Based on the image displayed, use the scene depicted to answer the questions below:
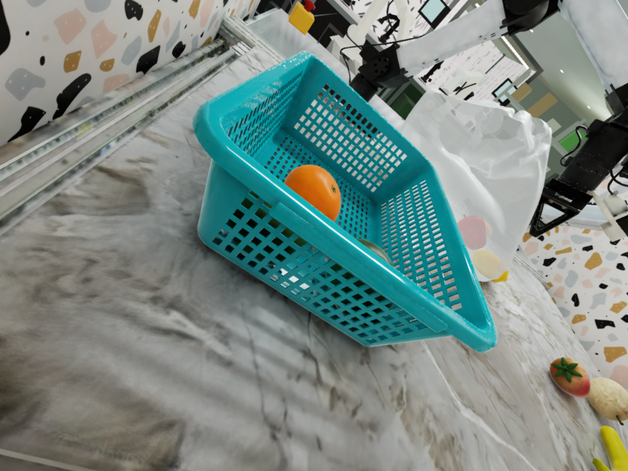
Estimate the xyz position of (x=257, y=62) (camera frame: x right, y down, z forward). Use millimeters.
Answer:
(-106, -329, 579)

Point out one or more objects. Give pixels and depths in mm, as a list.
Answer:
- cream colored pear (605, 392): 570 mm
- teal plastic basket (278, 100): 332 mm
- red fruit (570, 370): 524 mm

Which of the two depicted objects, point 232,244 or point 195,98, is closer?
point 232,244

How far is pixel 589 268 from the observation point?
0.980m

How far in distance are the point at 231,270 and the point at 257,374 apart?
0.081 m

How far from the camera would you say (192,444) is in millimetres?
166

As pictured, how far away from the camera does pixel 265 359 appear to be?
0.727 feet

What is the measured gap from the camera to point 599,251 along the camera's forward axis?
982mm

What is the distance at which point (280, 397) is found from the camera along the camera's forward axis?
0.212 metres

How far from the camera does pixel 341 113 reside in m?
0.739

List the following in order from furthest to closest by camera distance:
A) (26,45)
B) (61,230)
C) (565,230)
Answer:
(565,230) > (26,45) > (61,230)

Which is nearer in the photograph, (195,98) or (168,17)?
(195,98)

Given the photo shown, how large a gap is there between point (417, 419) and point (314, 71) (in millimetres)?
430

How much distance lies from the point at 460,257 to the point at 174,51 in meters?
0.505

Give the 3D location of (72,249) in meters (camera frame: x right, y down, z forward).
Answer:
(-0.144, 0.008, 0.187)

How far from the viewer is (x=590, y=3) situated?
1.521 ft

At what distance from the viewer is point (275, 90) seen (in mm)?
286

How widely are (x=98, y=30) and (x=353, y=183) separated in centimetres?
35.4
